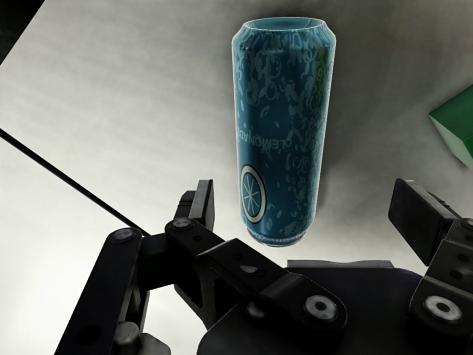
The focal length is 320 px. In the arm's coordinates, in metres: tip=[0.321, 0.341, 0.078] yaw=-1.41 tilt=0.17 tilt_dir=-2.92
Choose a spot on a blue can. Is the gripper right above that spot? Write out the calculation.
Blue can: pixel (290, 108)
Spot straight below the gripper: (286, 142)
Gap right in the picture ~ 0.001 m
Gap up in the picture ~ 0.023 m
Picture right, in the arm's axes = (cos(yaw), sin(yaw)) = (cos(-1.41), sin(-1.41)) = (0.160, -0.987)
Picture up, in the arm's axes = (-sin(yaw), cos(yaw)) = (0.987, 0.160)
Move = gap right * picture right + gap up * picture up = 0.001 * (0.160, -0.987) + 0.023 * (0.987, 0.160) = (0.023, 0.003) m
New position = tip + move = (0.321, 0.341) + (0.023, 0.003) = (0.344, 0.344) m
Distance to move = sqrt(0.023**2 + 0.003**2) = 0.023 m
Lined up (within 0.02 m)? 0.023 >= 0.02, so no
